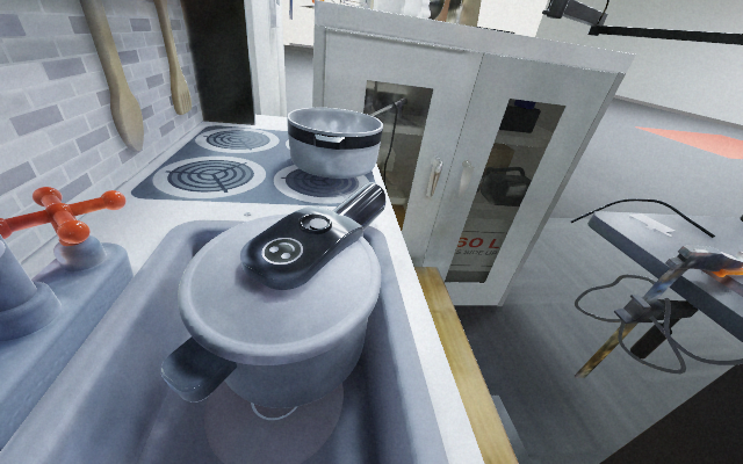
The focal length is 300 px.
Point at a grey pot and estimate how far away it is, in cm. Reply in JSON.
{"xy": [344, 144], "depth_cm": 34.3}
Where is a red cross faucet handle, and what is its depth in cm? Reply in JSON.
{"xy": [73, 232], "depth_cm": 15.1}
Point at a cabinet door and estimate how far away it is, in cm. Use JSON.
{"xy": [488, 175], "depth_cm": 103.1}
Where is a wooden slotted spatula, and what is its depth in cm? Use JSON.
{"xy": [178, 78], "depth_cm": 40.1}
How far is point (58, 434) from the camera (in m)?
0.130
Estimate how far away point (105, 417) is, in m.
0.155
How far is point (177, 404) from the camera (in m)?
0.208
